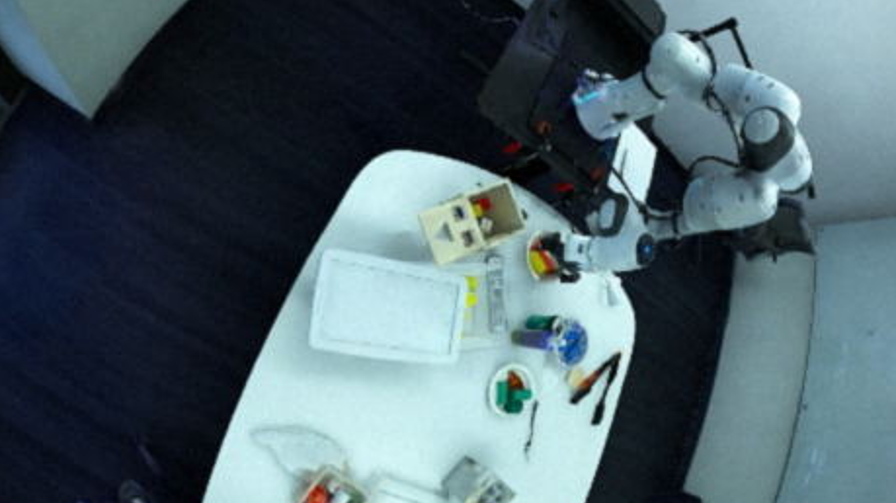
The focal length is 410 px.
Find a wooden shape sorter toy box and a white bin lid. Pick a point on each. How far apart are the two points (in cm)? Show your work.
Wooden shape sorter toy box: at (504, 225), depth: about 104.5 cm
White bin lid: at (362, 316), depth: about 78.1 cm
Difference across the image: about 35.7 cm
Depth difference = 104.5 - 78.1 = 26.4 cm
Distance = sqrt(difference across the image^2 + depth difference^2) = sqrt(35.7^2 + 26.4^2) = 44.4 cm
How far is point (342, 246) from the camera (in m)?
0.883
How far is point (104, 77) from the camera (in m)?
0.866
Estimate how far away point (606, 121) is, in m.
1.010
